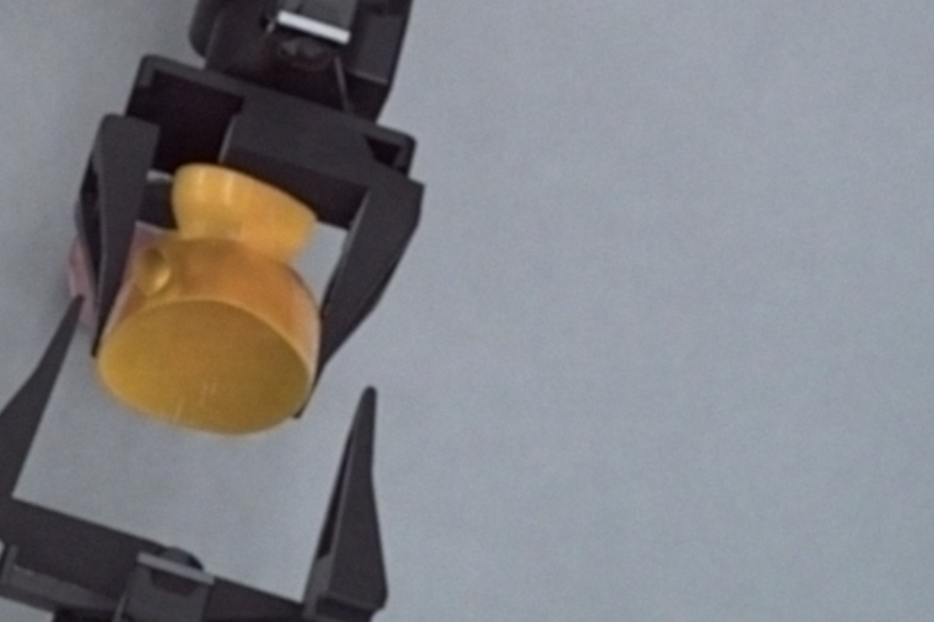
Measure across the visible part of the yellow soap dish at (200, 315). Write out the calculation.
Actual span ~ 6.6 cm
Edge pixels: (130, 273), (318, 336)
Span in pixels = sqrt((318 - 130)**2 + (336 - 273)**2) = 198 px
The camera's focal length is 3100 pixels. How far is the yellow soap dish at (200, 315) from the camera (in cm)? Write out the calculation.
Depth = focal length * actual span / span in pixels = 3100 * 6.6 / 198 = 103.3 cm
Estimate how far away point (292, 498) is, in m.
1.246
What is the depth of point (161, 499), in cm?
124.7
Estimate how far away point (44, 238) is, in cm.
128.6
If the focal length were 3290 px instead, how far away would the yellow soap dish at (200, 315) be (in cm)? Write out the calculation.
Depth = focal length * actual span / span in pixels = 3290 * 6.6 / 198 = 109.7 cm
